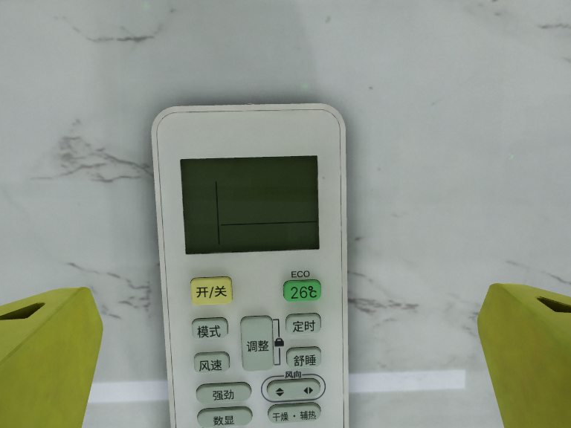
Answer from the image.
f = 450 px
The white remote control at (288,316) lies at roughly 0.132 metres from the camera.
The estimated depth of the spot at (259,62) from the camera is 0.141 metres.
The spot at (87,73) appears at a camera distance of 0.139 metres.
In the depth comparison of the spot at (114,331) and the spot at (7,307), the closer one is the spot at (7,307).
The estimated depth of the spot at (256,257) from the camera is 0.130 metres.
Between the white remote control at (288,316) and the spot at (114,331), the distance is 0.060 metres.
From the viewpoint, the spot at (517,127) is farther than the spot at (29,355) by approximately 0.076 metres.
